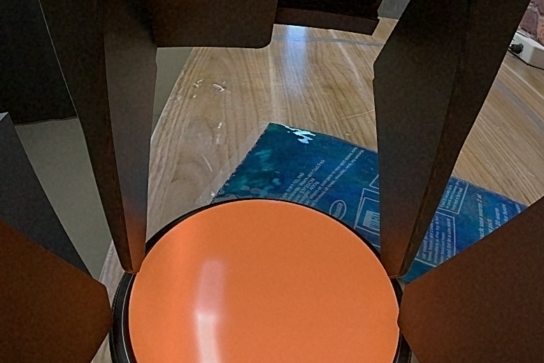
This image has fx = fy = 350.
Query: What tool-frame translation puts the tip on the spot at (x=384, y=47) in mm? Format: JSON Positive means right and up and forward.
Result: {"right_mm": 45, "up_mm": 70, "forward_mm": 47}
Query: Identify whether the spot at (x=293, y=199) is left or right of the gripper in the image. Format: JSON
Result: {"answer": "right"}
